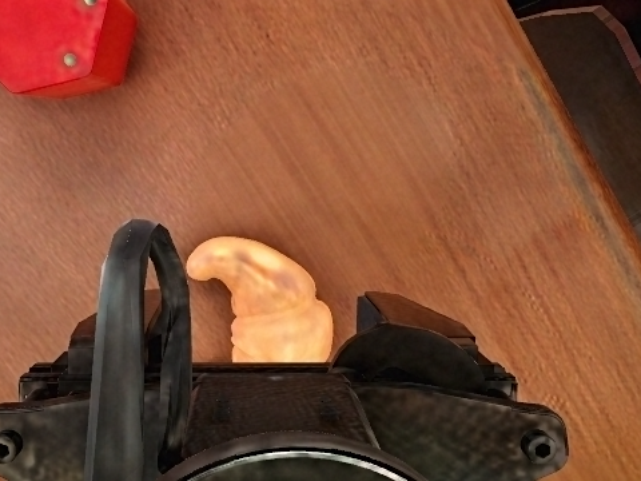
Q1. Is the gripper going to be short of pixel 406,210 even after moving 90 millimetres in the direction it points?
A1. no

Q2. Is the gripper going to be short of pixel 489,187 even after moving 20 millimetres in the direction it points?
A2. yes

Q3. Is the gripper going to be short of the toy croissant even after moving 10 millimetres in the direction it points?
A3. yes

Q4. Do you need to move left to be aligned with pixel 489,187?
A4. no

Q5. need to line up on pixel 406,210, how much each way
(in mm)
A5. right: 50 millimetres; up: 31 millimetres

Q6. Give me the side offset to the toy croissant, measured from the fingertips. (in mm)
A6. right: 11 millimetres

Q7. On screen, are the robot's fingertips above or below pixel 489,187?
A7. below

